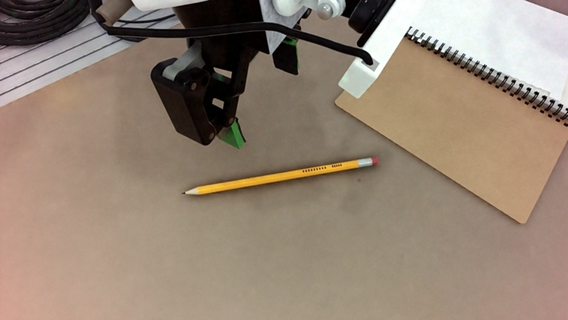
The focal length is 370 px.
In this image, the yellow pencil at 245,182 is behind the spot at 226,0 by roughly 146 millimeters.
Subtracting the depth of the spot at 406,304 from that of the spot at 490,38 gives 131 millimeters.
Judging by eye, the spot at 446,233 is 327 millimeters from the camera.
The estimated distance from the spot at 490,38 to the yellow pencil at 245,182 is 330 millimeters.
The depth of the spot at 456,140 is 370 millimeters.
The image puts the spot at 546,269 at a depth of 315 millimeters.
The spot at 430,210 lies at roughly 337 millimeters from the camera.
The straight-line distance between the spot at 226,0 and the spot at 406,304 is 259 millimeters.
